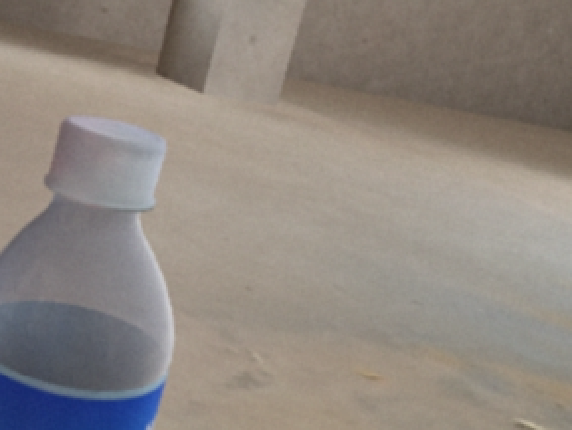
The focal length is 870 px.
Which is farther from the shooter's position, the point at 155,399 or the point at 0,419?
the point at 155,399

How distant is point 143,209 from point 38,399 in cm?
6.2

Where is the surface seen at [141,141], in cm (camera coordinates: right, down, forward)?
(-4.0, -2.1, 24.1)

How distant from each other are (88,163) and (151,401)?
75mm

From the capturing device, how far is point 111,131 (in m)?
0.242

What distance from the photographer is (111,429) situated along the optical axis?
0.247m

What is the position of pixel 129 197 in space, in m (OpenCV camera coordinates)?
(-0.044, -0.005, 0.243)

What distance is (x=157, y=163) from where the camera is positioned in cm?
24.7

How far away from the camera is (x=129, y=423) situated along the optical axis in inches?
9.91

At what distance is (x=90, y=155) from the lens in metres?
0.236

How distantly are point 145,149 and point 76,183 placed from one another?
2.2cm

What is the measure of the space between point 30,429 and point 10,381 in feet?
0.049

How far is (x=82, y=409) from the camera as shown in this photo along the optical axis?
0.787 ft

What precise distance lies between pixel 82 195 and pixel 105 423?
0.067m

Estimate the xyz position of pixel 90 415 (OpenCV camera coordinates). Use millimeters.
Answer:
(-56, 57, 241)

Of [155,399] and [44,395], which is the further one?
[155,399]

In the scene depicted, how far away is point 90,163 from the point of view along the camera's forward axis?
237 mm

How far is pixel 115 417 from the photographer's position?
0.247 metres

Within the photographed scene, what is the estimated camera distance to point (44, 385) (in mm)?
236
